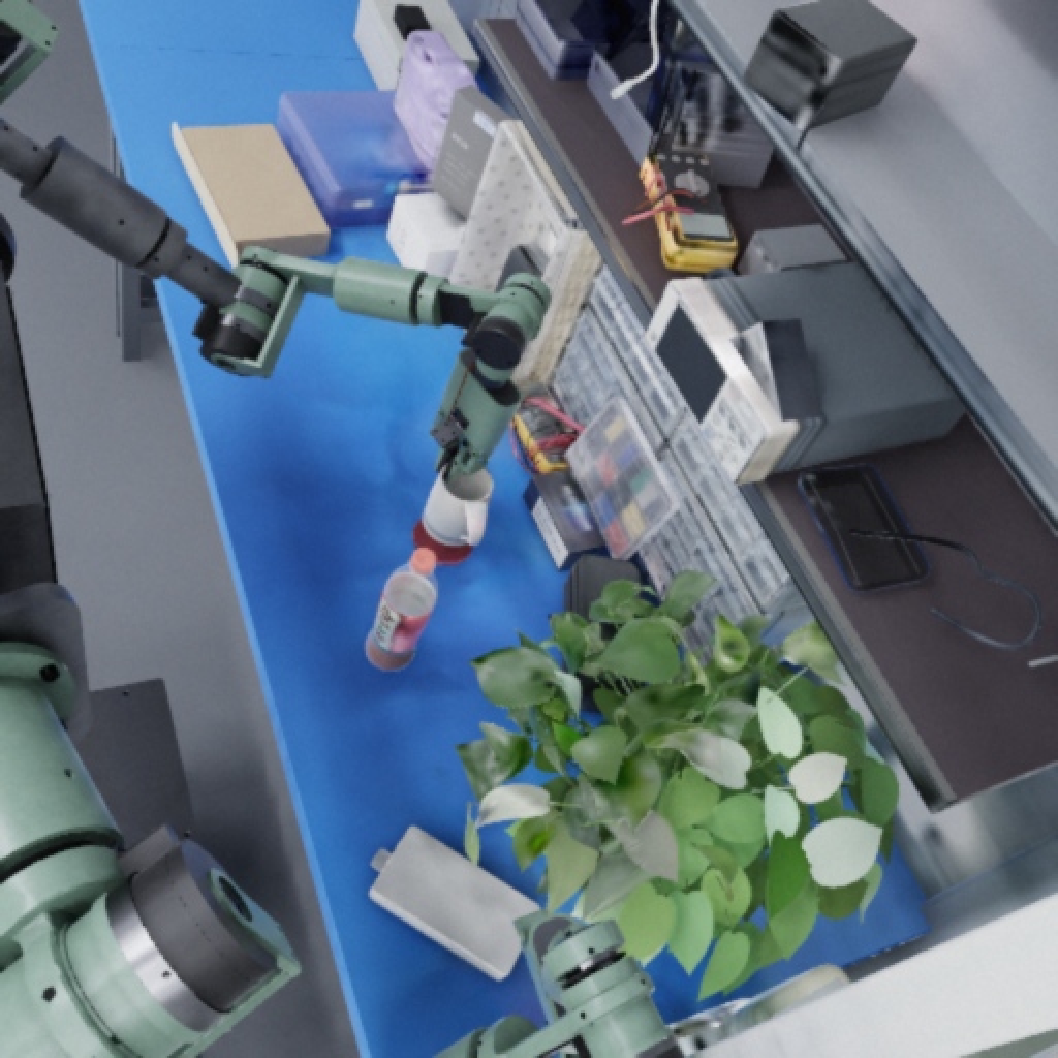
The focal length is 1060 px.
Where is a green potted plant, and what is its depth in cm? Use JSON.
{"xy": [656, 835], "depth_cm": 108.9}
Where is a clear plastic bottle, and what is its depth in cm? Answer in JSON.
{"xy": [410, 589], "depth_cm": 122.2}
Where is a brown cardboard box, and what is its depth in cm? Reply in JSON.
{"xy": [222, 176], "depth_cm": 173.8}
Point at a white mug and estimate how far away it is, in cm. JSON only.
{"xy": [468, 513], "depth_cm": 138.0}
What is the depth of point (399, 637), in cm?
128.8
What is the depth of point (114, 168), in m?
2.165
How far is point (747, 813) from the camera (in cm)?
112.3
